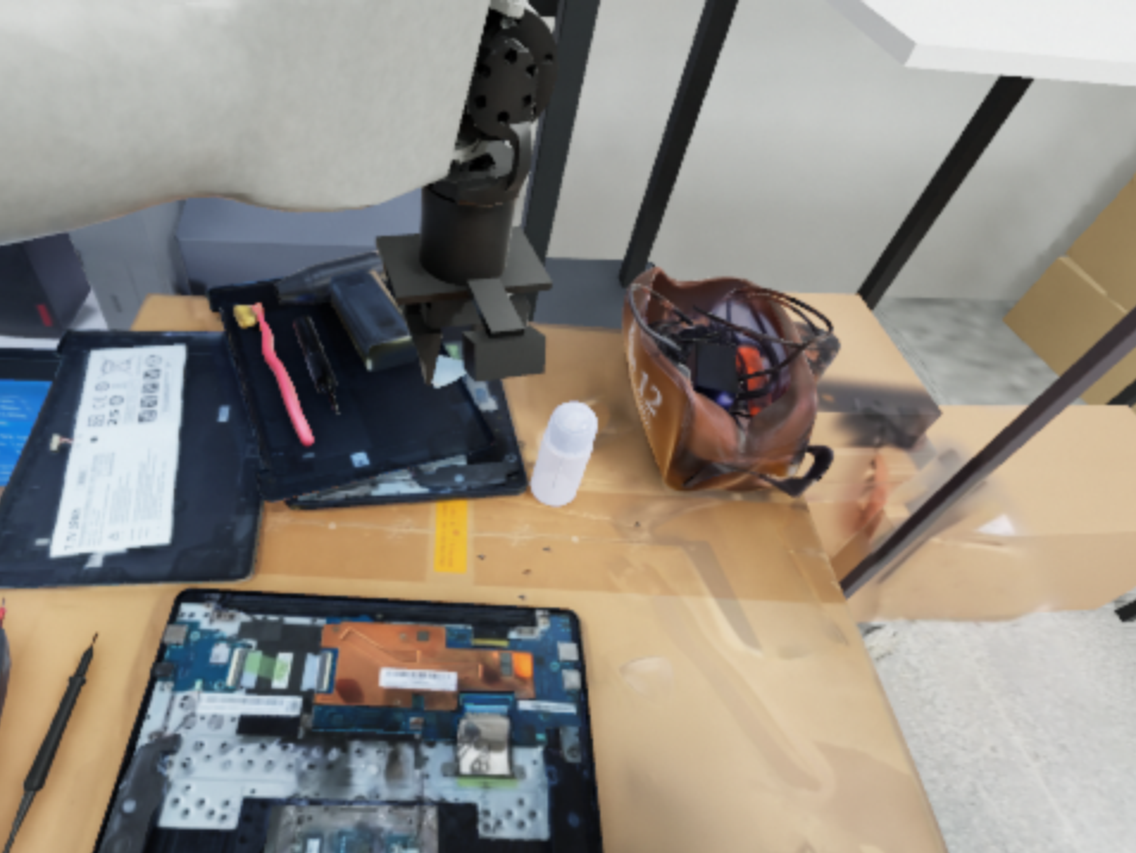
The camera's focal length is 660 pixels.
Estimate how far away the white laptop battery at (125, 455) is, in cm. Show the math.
Real size ≈ 10.4 cm
Opposite edges: (52, 450), (178, 459)
Apparent size = √((178 - 52)² + (459 - 450)²) = 126 px
Depth = focal length × real size / apparent size = 660 × 10.4 / 126 = 54.5 cm
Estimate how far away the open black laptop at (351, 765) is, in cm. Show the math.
Real size ≈ 29.2 cm
Opposite edges: (121, 762), (595, 769)
Apparent size = √((595 - 121)² + (769 - 762)²) = 474 px
Depth = focal length × real size / apparent size = 660 × 29.2 / 474 = 40.7 cm
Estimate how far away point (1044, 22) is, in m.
0.720
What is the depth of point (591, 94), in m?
2.006
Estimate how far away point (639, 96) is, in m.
2.026
